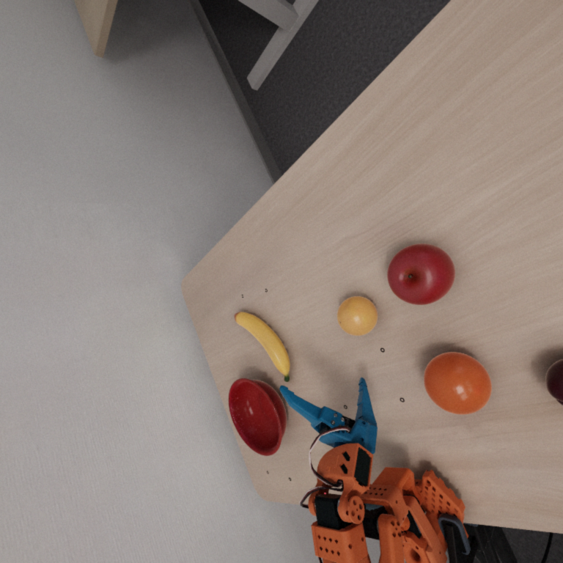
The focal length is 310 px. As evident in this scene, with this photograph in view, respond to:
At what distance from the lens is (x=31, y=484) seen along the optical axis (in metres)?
0.58

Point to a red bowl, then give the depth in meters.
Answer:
(265, 410), 0.702 meters

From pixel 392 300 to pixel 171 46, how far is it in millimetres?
1615

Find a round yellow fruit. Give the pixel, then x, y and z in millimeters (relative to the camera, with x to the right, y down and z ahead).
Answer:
(361, 317), at (113, 50, 440)

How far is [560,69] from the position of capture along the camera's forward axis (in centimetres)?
30.5

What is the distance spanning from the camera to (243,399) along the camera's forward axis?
2.359ft

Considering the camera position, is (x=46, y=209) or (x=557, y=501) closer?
(x=557, y=501)

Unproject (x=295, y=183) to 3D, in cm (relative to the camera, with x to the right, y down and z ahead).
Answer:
(2.5, -17.3, 54.9)

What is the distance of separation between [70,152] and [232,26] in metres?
1.24

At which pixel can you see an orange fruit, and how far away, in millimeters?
(451, 382), 353 millimeters

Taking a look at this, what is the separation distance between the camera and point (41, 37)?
3.286 feet

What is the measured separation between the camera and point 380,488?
40.3cm

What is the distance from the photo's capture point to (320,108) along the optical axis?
1.33 meters

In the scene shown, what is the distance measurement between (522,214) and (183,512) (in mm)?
852

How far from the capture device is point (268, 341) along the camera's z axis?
612 millimetres

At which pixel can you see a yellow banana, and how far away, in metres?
[252,327], 0.637 metres

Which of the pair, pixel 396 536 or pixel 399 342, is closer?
pixel 396 536

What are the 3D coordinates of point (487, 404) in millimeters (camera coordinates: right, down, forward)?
(261, 155, 393)

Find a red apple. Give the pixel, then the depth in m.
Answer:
(412, 283), 0.366 m

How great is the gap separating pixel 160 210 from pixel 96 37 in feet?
2.00

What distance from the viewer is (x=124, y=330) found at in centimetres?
78.9

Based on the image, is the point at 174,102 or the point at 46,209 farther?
the point at 174,102
